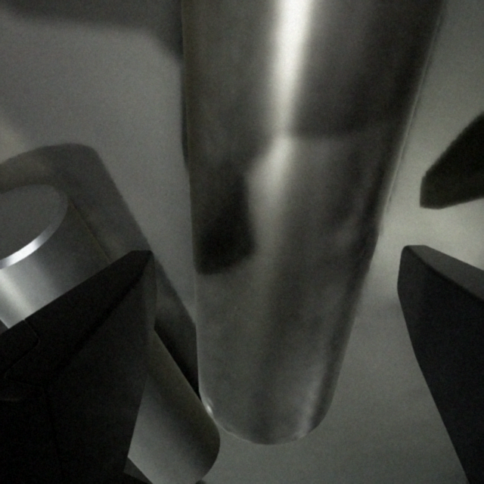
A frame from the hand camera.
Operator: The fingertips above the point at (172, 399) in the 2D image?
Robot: Yes.
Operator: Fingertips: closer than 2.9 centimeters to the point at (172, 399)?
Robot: No.
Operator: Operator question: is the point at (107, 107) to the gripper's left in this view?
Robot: Yes.
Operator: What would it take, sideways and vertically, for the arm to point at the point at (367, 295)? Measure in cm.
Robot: Right: 2.5 centimeters and down: 2.0 centimeters.
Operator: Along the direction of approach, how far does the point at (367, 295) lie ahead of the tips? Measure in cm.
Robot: About 2.4 centimeters.
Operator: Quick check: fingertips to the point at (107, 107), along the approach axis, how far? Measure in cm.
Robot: About 1.6 centimeters.
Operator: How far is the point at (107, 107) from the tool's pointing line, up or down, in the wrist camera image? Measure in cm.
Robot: Up: 2.9 centimeters.
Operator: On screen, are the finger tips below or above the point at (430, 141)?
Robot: Below.
